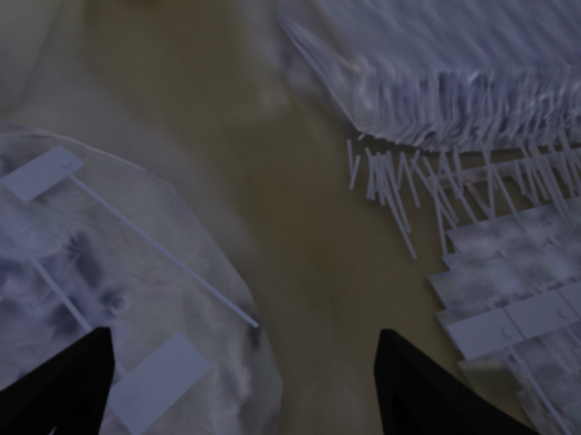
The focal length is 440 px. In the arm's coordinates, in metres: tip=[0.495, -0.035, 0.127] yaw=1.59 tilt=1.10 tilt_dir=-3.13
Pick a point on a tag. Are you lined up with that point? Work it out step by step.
Tag: at (125, 411)
Spot straight below the gripper: (239, 413)
Error right in the picture ≈ -0.042 m
Error up in the picture ≈ -0.003 m
Picture right, in the arm's axes = (cos(yaw), sin(yaw)) = (cos(1.59), sin(1.59)) = (-0.019, 1.000)
Picture up, in the arm's axes = (-sin(yaw), cos(yaw)) = (-1.000, -0.019)
Move = error right × picture right + error up × picture up = -0.042 × (-0.019, 1.000) + (-0.003) × (-1.000, -0.019) = (0.004, -0.042) m
Goal = tip + move = (0.495, -0.035) + (0.004, -0.042) = (0.499, -0.077) m
Length of the move = √(0.004² + (-0.042)²) = 0.042 m
Lined up (within 0.02 m)? 0.042 ≥ 0.02, so no
